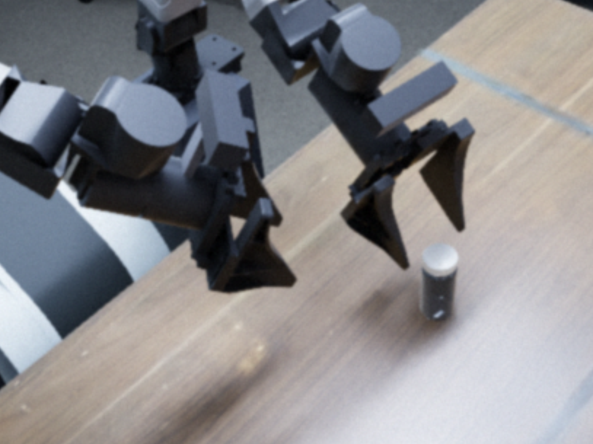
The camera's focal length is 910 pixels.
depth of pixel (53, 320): 130 cm
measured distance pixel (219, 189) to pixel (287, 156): 170 cm
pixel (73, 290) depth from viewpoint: 132 cm
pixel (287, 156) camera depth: 246 cm
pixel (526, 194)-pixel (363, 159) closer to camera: Pixel (363, 159)
